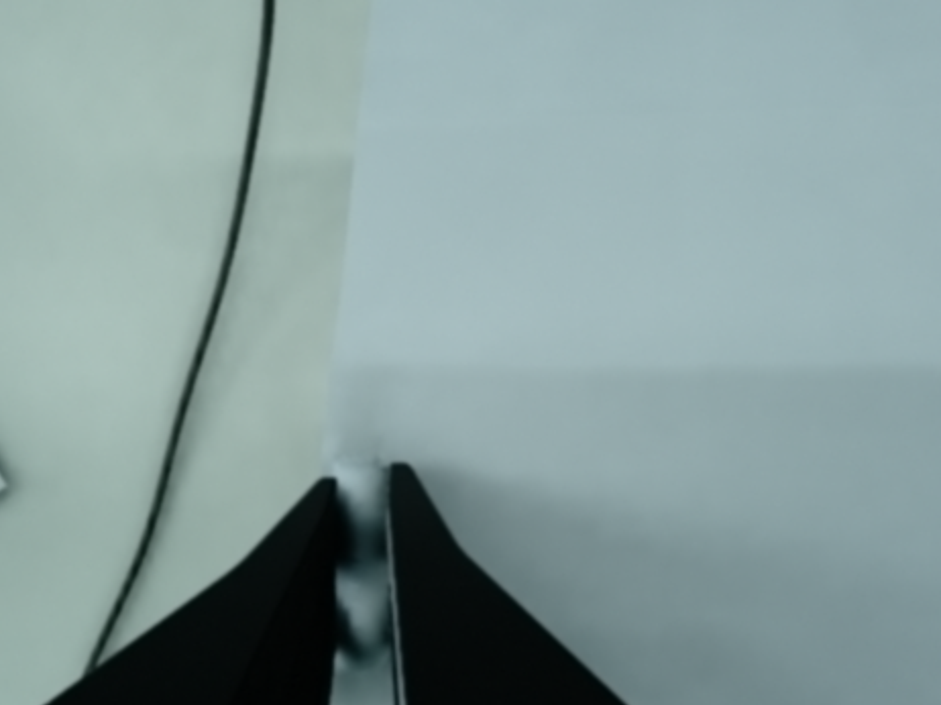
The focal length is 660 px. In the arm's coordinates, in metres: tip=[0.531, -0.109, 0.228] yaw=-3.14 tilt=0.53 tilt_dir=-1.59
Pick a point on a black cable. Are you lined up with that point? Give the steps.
Black cable: pixel (267, 3)
Spot straight below the gripper: (385, 422)
Error right in the picture ≈ -0.037 m
Error up in the picture ≈ 0.140 m
Picture right, in the arm's axes = (cos(yaw), sin(yaw)) = (cos(-3.14), sin(-3.14)) = (-1.000, -0.002)
Picture up, in the arm's axes = (-sin(yaw), cos(yaw)) = (0.002, -1.000)
Move = error right × picture right + error up × picture up = -0.037 × (-1.000, -0.002) + 0.140 × (0.002, -1.000) = (0.037, -0.140) m
Goal = tip + move = (0.531, -0.109) + (0.037, -0.140) = (0.568, -0.249) m
Length of the move = √(0.037² + (-0.140)²) = 0.145 m
Lined up (within 0.02 m)? 0.145 ≥ 0.02, so no
